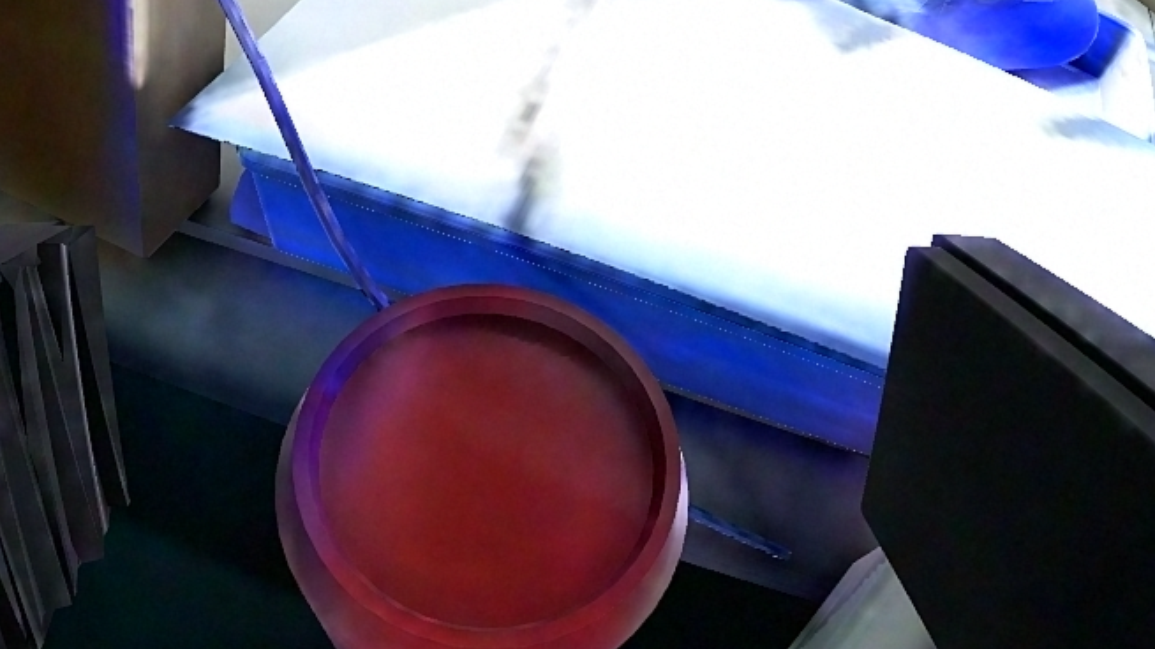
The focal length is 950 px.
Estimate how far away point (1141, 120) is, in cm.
32.4
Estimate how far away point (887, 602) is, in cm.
22.3
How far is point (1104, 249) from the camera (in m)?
0.261
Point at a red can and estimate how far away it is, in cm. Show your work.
Location: (432, 524)
Endpoints: (321, 625), (641, 359)
Size in the image = sqrt((641 - 321)**2 + (625 - 359)**2) = 416 px
Physical size ~ 5.4 cm
Distance from the camera = focal length * physical size / size in the image = 950 * 5.4 / 416 = 12.3 cm
